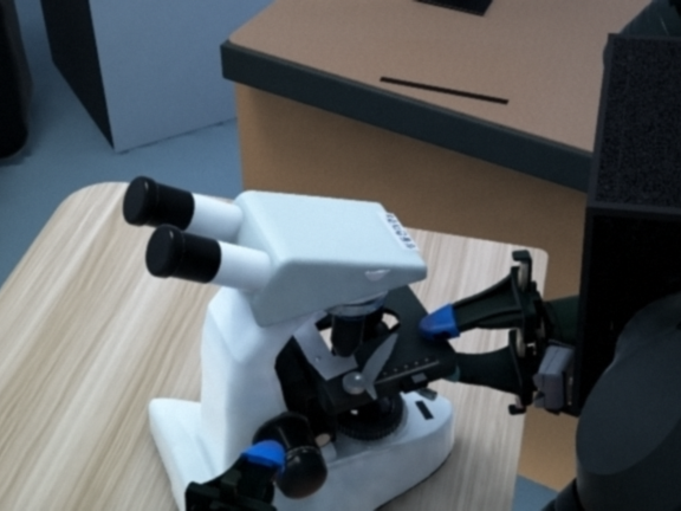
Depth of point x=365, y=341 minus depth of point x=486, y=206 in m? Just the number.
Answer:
-0.71
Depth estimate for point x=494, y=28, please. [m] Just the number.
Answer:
1.63
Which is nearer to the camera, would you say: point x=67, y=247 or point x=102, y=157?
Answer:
point x=67, y=247
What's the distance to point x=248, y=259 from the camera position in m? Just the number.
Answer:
0.74
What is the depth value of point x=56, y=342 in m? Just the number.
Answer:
1.13
